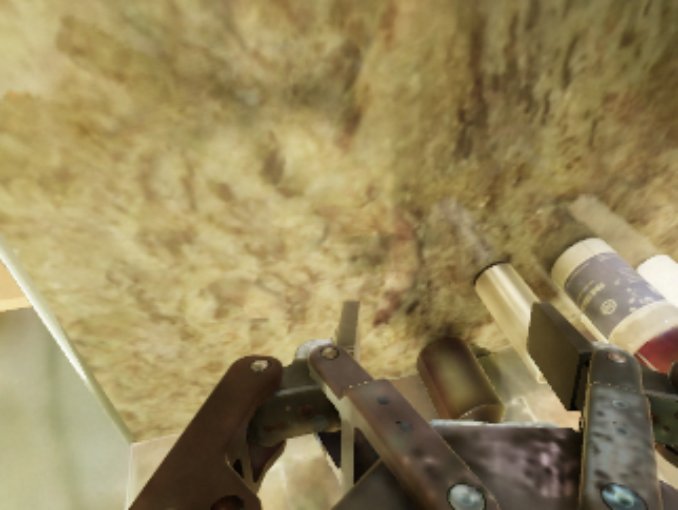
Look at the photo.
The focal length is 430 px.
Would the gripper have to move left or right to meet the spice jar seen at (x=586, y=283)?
right
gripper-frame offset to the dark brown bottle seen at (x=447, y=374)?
right 0.028 metres, down 0.102 metres, forward 0.122 metres
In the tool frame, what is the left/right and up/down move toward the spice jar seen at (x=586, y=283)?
right 0.118 metres, down 0.029 metres
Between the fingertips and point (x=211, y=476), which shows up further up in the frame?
the fingertips
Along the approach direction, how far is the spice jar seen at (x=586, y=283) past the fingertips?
0.121 metres
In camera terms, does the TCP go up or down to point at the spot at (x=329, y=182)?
up
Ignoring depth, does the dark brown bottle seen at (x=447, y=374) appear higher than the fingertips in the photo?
no
